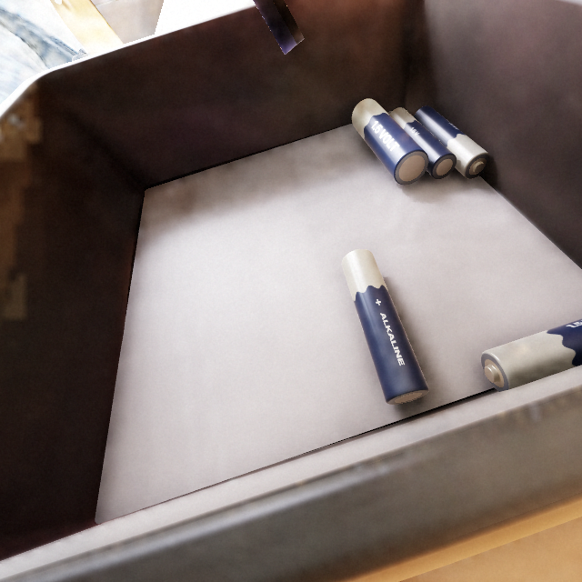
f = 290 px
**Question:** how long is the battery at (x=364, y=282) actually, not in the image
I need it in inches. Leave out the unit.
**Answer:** 1.7

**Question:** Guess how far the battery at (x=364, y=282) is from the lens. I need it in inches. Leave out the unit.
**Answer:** 3.2

